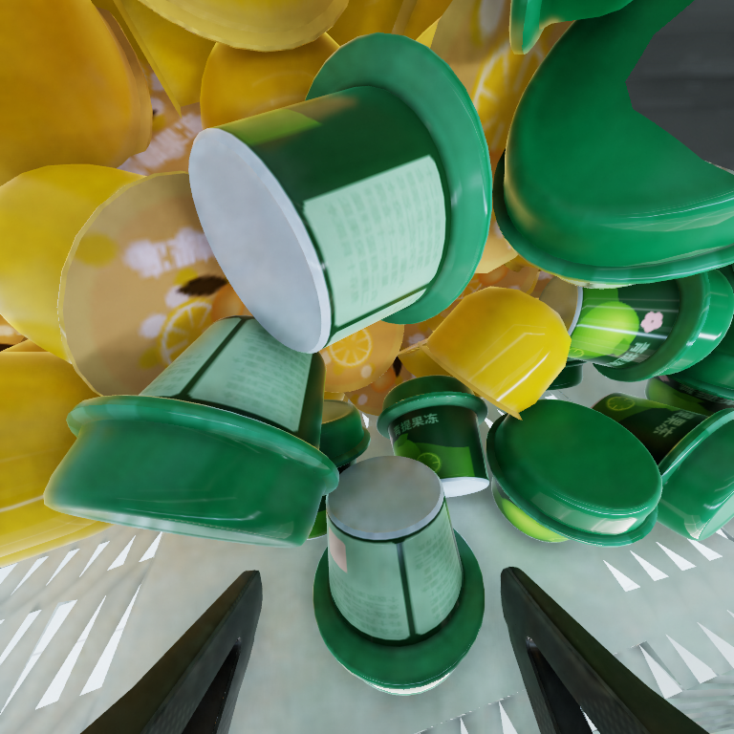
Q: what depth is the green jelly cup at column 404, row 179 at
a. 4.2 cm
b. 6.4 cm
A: a
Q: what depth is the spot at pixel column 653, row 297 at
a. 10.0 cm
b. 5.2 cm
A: a
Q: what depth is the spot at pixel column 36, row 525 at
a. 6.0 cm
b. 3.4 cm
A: a
